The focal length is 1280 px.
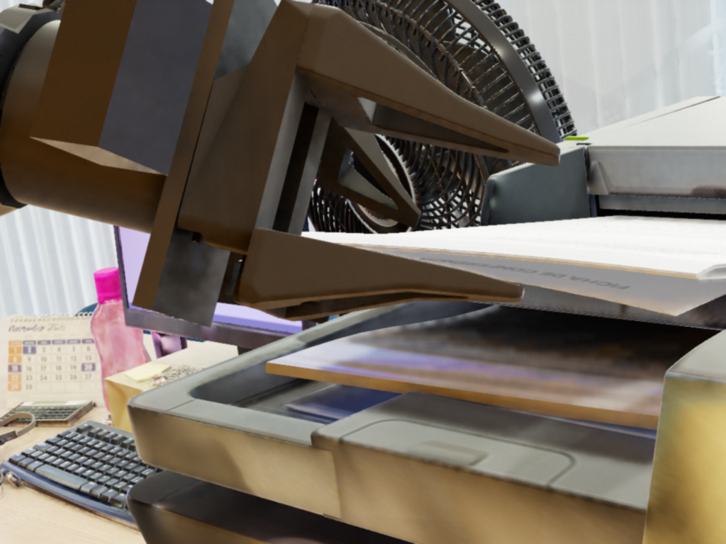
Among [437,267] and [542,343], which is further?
[542,343]

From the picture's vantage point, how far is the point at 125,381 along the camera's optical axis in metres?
1.81

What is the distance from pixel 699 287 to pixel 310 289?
139mm

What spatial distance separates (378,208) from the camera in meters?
0.78

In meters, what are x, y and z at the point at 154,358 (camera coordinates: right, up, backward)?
(-0.357, -0.149, -2.191)

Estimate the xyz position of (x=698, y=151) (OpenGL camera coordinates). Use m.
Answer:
(0.172, 0.062, -0.656)

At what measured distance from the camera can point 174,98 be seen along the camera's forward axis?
29.6cm

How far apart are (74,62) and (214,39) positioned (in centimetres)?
7.2

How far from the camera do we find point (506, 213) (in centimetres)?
65.2

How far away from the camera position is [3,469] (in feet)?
5.66

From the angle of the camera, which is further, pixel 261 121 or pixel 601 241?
pixel 601 241

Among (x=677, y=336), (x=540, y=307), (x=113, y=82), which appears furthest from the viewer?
(x=677, y=336)

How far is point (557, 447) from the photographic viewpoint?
0.41 meters

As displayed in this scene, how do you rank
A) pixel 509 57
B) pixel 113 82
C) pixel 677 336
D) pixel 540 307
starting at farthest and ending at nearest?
pixel 509 57, pixel 677 336, pixel 540 307, pixel 113 82

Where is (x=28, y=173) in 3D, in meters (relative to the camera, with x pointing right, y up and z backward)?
(-0.097, 0.029, -0.370)

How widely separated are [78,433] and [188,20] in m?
1.57

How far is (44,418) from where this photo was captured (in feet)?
6.29

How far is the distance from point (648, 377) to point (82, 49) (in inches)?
9.92

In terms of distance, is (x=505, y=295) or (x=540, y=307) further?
(x=540, y=307)

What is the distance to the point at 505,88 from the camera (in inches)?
53.51

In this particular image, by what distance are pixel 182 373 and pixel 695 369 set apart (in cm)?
150.6

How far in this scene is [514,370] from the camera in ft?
1.59

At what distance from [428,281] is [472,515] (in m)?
0.09
